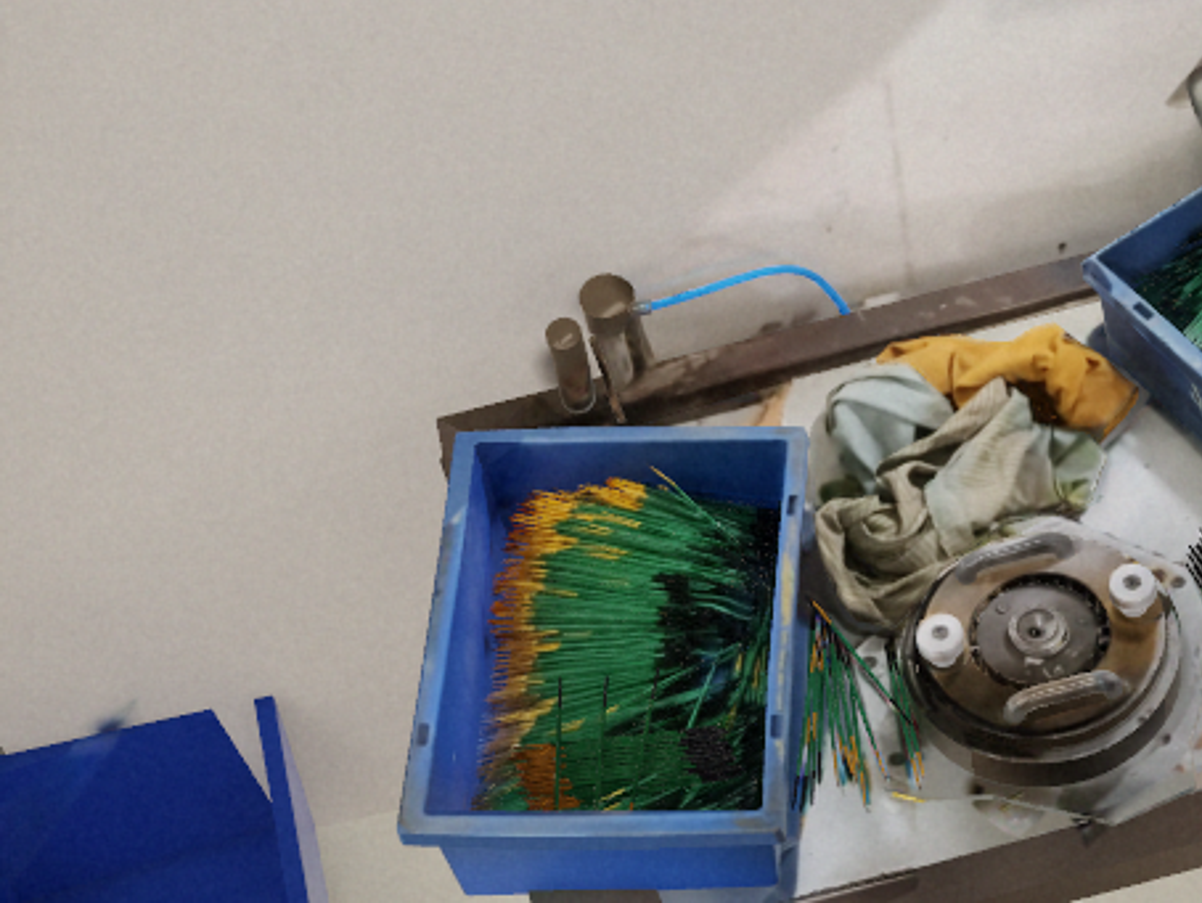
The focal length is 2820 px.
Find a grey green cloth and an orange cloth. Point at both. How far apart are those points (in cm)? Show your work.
Grey green cloth: pixel (972, 470), depth ≈ 257.2 cm
Orange cloth: pixel (1089, 377), depth ≈ 261.5 cm
Difference in the image plane ≈ 13.9 cm
Depth difference = 261.5 − 257.2 = 4.3 cm
Total distance = √(difference in the image plane² + depth difference²) = √(13.9² + 4.3²) = 14.5 cm
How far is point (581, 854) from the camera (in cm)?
236.0
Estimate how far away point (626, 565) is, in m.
2.538
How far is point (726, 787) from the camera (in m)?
2.451
